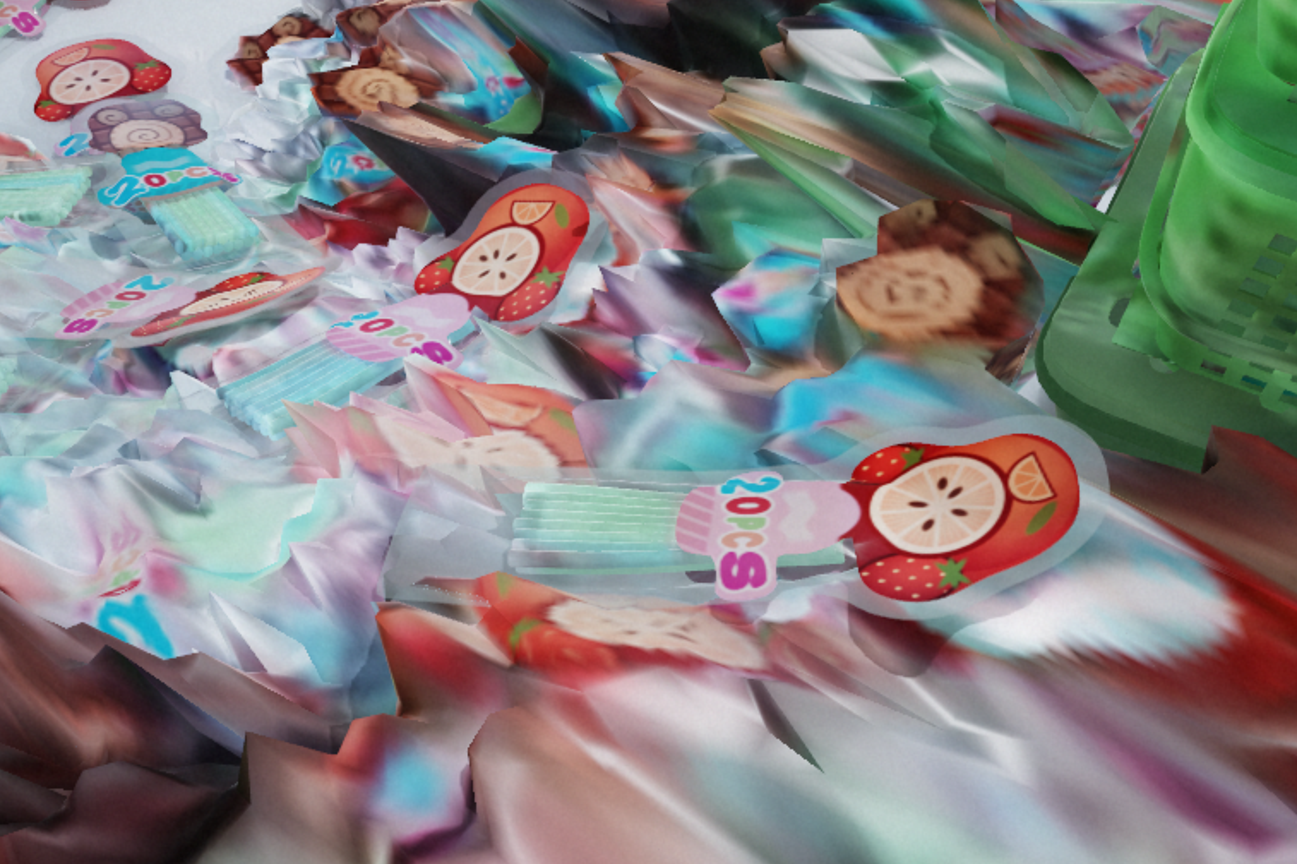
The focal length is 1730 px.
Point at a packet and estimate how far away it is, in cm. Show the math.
Pixel: (742, 530)
Edges: (382, 566), (1108, 506)
Span in pixels = sqrt((1108 - 382)^2 + (566 - 506)^2) = 728 px
True span ≈ 16.6 cm
Depth = focal length * true span / span in pixels = 1730 * 16.6 / 728 = 39.4 cm
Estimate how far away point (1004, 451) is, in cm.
41.3
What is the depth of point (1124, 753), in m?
0.37
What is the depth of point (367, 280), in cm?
57.6
